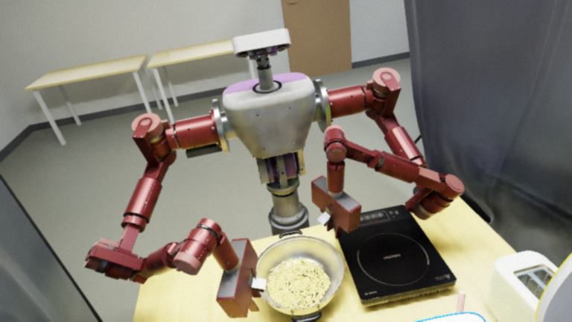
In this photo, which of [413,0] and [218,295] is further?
[413,0]

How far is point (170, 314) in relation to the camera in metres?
1.04

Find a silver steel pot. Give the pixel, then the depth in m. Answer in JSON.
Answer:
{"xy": [328, 261], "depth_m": 1.102}

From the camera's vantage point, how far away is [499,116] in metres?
1.44

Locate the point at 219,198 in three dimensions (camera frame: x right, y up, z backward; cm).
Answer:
(-53.5, -30.2, -275.5)

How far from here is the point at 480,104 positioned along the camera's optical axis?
5.067ft

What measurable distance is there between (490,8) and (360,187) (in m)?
1.49

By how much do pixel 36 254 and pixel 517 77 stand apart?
185.8 centimetres

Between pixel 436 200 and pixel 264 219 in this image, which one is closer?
pixel 436 200

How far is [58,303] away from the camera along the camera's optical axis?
3.834ft

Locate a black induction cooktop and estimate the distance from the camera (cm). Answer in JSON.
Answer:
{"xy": [389, 256], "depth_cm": 105.2}

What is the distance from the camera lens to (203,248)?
66.3 cm

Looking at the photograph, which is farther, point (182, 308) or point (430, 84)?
point (430, 84)

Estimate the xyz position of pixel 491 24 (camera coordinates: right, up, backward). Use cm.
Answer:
(86.2, 57.4, -144.1)

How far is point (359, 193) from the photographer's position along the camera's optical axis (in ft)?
8.43

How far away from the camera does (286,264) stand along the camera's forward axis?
1.13 meters

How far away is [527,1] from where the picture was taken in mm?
1244

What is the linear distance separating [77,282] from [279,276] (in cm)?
175.1

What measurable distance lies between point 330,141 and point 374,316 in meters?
0.50
